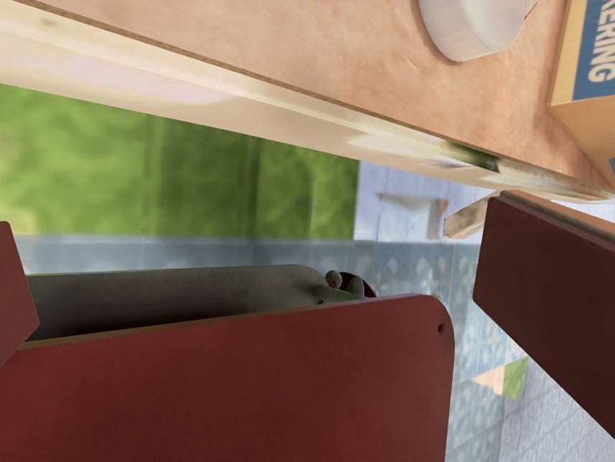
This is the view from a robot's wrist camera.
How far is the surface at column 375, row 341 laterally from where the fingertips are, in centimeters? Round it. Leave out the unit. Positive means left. -10
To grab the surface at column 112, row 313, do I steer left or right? left
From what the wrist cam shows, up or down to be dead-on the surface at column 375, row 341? down
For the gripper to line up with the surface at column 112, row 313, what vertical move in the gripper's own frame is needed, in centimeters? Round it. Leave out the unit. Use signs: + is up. -17
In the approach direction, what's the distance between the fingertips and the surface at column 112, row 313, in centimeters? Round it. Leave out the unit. 25
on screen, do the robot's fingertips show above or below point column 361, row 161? below
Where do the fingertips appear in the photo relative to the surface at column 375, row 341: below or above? above
